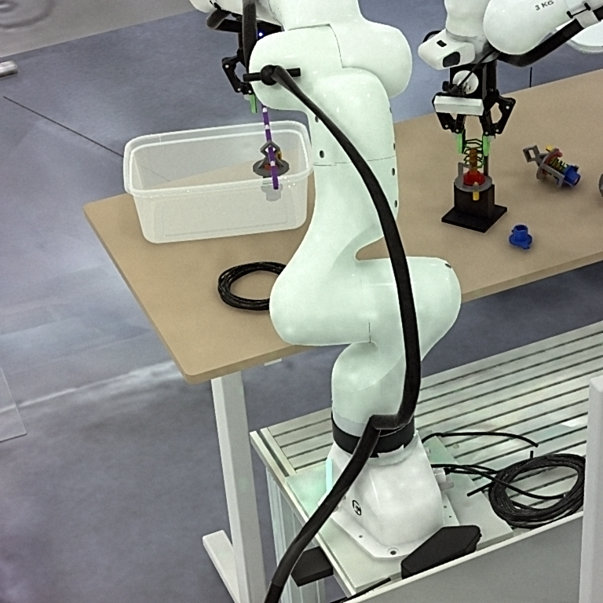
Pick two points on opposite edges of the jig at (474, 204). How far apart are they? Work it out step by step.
Actual size ≈ 9.2 cm
Opposite edges: (453, 199), (504, 212)
Size in pixels = √((504 − 453)² + (212 − 199)²) = 53 px
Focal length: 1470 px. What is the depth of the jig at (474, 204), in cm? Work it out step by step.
Depth = focal length × actual size ÷ size in pixels = 1470 × 9.2 ÷ 53 = 255.2 cm
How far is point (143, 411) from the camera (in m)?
3.603
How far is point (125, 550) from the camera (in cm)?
320.3
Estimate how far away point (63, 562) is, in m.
3.185
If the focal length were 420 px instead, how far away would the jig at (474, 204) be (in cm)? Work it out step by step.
Depth = focal length × actual size ÷ size in pixels = 420 × 9.2 ÷ 53 = 72.9 cm
